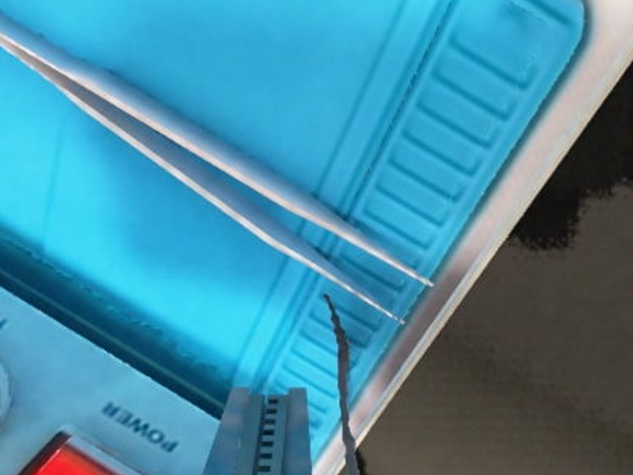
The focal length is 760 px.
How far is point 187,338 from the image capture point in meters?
0.201

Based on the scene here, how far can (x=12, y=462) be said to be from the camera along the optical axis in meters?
0.160

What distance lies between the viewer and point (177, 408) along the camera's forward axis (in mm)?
189

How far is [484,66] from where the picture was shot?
145 mm

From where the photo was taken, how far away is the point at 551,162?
0.142 meters

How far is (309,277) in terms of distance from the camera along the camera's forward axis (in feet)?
0.585

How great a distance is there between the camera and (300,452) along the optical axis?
125 millimetres

